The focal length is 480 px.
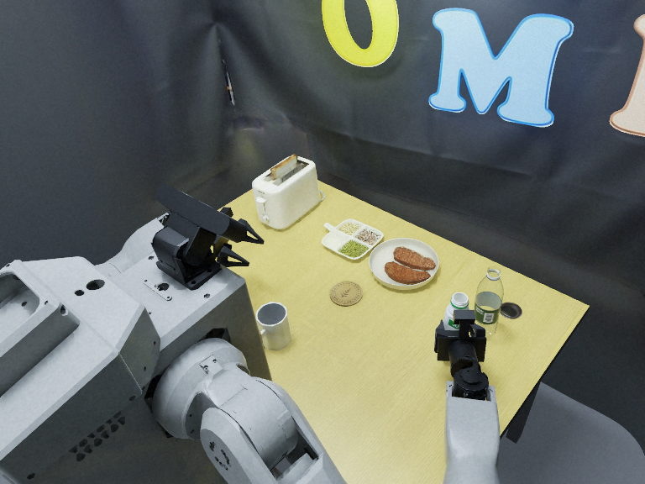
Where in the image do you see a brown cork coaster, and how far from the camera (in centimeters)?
(348,292), 141.6 centimeters

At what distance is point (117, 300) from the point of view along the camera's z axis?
0.629 meters

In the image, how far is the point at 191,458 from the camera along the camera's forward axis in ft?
2.685

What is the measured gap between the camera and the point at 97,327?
0.587 m

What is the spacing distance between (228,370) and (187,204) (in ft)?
0.840

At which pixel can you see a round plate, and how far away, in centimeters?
(376, 256), 151.7 centimeters

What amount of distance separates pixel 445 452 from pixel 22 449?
660mm

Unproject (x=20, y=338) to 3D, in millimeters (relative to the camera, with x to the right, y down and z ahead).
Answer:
(-334, 106, 534)

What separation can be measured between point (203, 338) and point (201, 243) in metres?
0.145

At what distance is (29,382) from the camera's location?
1.790 feet

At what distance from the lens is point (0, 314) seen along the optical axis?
2.021 ft

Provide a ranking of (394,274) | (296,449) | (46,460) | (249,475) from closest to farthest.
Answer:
1. (46,460)
2. (249,475)
3. (296,449)
4. (394,274)

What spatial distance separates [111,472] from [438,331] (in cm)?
69.4

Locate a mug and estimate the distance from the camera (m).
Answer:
(275, 318), 1.318 m

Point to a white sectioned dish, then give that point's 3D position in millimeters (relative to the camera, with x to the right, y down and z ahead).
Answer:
(337, 235), at (49, -21, 1616)

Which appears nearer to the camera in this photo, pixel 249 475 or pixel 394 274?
pixel 249 475

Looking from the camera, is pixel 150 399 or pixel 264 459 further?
pixel 150 399

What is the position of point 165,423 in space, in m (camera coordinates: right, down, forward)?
(-0.224, 0.259, 0.689)

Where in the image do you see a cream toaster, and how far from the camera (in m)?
(270,192), 1.566 m

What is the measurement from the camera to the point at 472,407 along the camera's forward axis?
88.6 centimetres

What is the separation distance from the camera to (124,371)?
0.569m

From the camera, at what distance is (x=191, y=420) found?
2.263 feet

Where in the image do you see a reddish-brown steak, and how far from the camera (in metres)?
[401, 277], 1.425 metres
